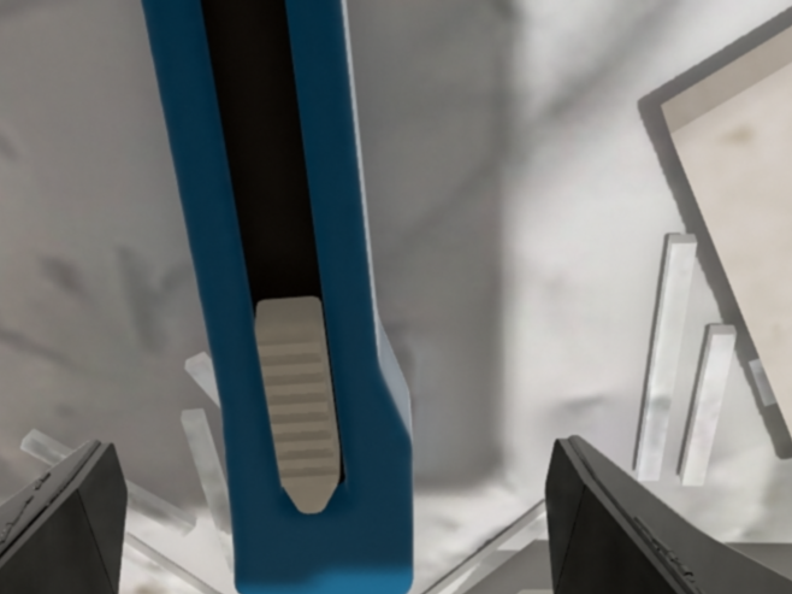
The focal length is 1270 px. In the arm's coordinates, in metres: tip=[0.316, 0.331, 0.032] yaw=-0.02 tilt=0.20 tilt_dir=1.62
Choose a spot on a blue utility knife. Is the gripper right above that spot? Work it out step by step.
Blue utility knife: pixel (243, 115)
Where the gripper would land: (333, 342)
Offset right in the picture: about -0.009 m
Offset up in the picture: about 0.030 m
Picture right, in the arm's axes = (cos(yaw), sin(yaw)) = (cos(-0.02), sin(-0.02)) = (1.000, -0.020)
Picture up, in the arm's axes = (-sin(yaw), cos(yaw)) = (0.020, 1.000)
Move = offset right * picture right + offset up * picture up = -0.009 * (1.000, -0.020) + 0.030 * (0.020, 1.000) = (-0.008, 0.030) m
Goal = tip + move = (0.316, 0.331) + (-0.008, 0.030) = (0.308, 0.361) m
Length of the move = sqrt((-0.008)^2 + 0.030^2) = 0.031 m
Lined up (within 0.02 m)? 0.031 >= 0.02, so no
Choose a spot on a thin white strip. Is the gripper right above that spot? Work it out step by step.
Thin white strip: pixel (709, 416)
Where the gripper would land: (333, 342)
Offset right in the picture: about 0.052 m
Offset up in the picture: about -0.024 m
Picture right, in the arm's axes = (cos(yaw), sin(yaw)) = (cos(-0.02), sin(-0.02)) = (1.000, -0.020)
Picture up, in the arm's axes = (-sin(yaw), cos(yaw)) = (0.020, 1.000)
Move = offset right * picture right + offset up * picture up = 0.052 * (1.000, -0.020) + (-0.024) * (0.020, 1.000) = (0.052, -0.025) m
Goal = tip + move = (0.316, 0.331) + (0.052, -0.025) = (0.368, 0.306) m
Length of the move = sqrt(0.052^2 + (-0.025)^2) = 0.058 m
Lined up (within 0.02 m)? 0.058 >= 0.02, so no
